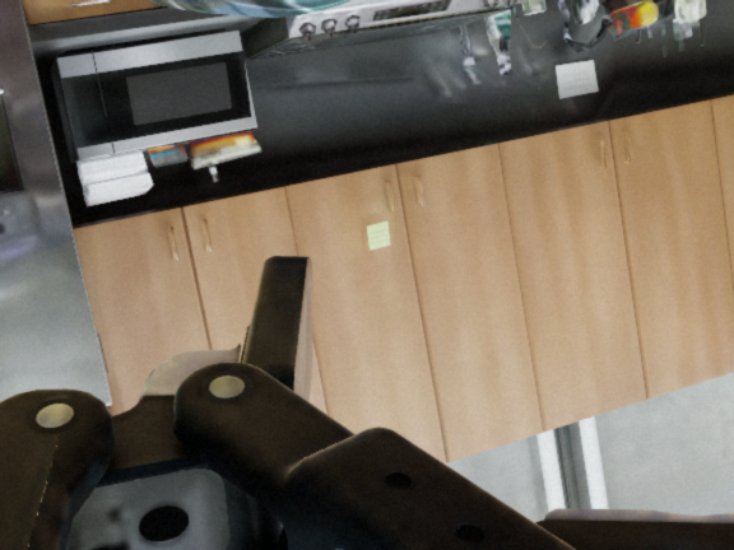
Input: depth from camera for the spot at (154, 542)
Output: Roughly 11.1 centimeters.
Input: The spot at (272, 329) is how far from the camera?
Output: Roughly 12.9 centimeters.
Input: Please report the distance between the lens and the spot at (349, 472).
Output: Roughly 9.0 centimeters.
Input: please estimate depth for the spot at (45, 467)
Output: Roughly 9.8 centimeters.
Input: Is the spot at (577, 523) nearer to the camera than the spot at (265, 546), or the other way round?
Output: The spot at (577, 523).
Input: The spot at (279, 311): less than 8 centimeters from camera?
Output: Nope.
Input: Distance between the spot at (577, 523) and the spot at (265, 546) please
Output: Roughly 4.0 centimeters.
Input: Report the point-to-point distance between the spot at (279, 311) and the spot at (272, 329).
Output: Roughly 0.5 centimeters.
